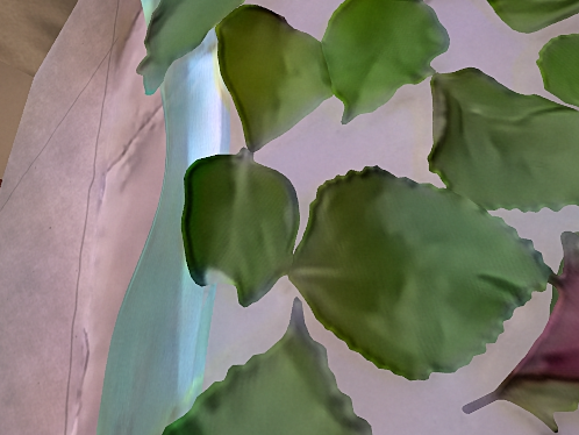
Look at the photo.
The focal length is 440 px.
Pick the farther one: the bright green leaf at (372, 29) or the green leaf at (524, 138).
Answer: the bright green leaf
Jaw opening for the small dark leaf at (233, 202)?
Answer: 43 mm
